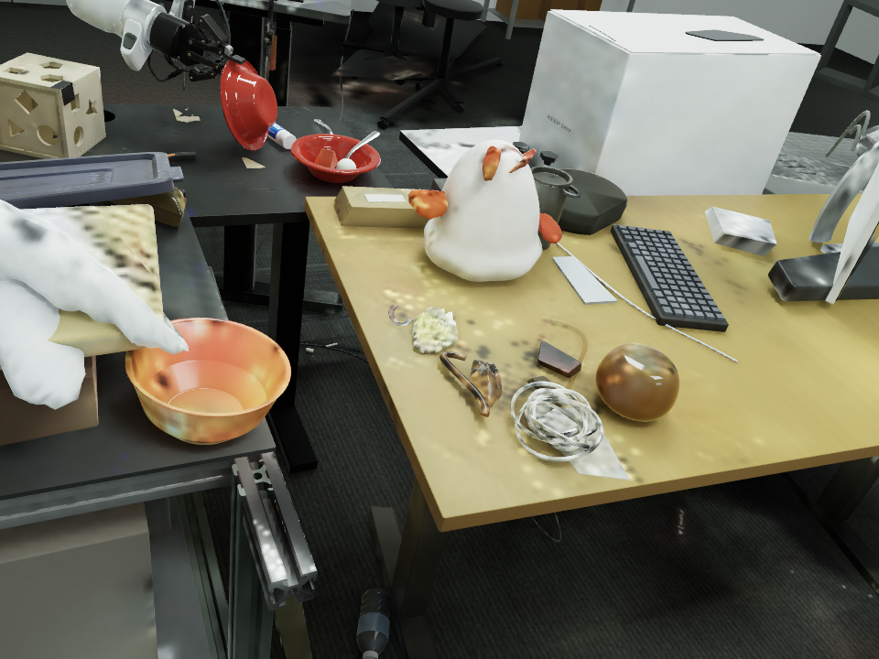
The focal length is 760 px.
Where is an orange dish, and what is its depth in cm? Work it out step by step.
Pixel: (236, 384)
Edges: (149, 418), (267, 335)
Apparent span = √((267 - 149)² + (418 - 335)²) = 144 px
True span ≈ 16.6 cm
Distance = focal length · true span / apparent span = 760 · 16.6 / 144 = 87.6 cm
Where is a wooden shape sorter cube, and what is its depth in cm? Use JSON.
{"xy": [24, 102], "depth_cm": 144.5}
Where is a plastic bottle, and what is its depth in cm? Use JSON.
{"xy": [379, 633], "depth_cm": 149.2}
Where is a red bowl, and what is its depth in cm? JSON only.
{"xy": [244, 83], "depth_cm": 147.3}
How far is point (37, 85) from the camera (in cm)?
132.1
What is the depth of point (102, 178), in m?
1.062
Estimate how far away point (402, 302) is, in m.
1.188
